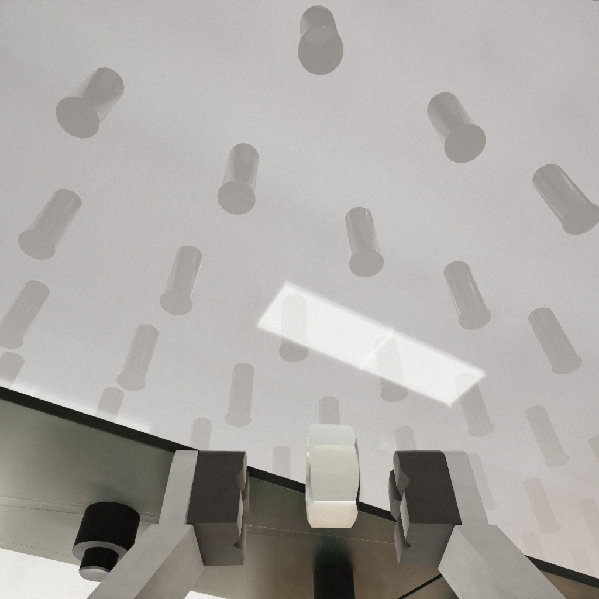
Prompt: What's the camera depth reading for the surface at column 124, row 525? (in centimetres)
Response: About 13.2 centimeters

Prompt: Where along the depth axis is the surface at column 231, row 482, counting from the camera? (in centimetres)
Response: About 10.1 centimeters

Prompt: Is the surface at column 392, row 591 or is the metal hex nut at pixel column 330, row 450 the farther one from the camera?
Response: The surface at column 392, row 591

Prompt: What is the true 3D distance from the metal hex nut at pixel column 330, row 450 to the surface at column 128, row 479? (in centimetres)
Response: About 5.4 centimeters

Prompt: quick q: the surface at column 128, row 479 under 6 centimeters from the cam? Write 1 for yes and 0 for no.
Response: 0

Prompt: Depth to the surface at column 320, row 458, please. (in centimetres)
Response: About 10.6 centimeters

Prompt: Which would the camera see as farther away: the surface at column 75, row 513 or the surface at column 461, row 497?
Response: The surface at column 75, row 513

Prompt: Estimate how far the surface at column 320, row 458 lies from the surface at column 461, row 497 in the physical scene. (in centimetres)
Response: About 2.8 centimeters

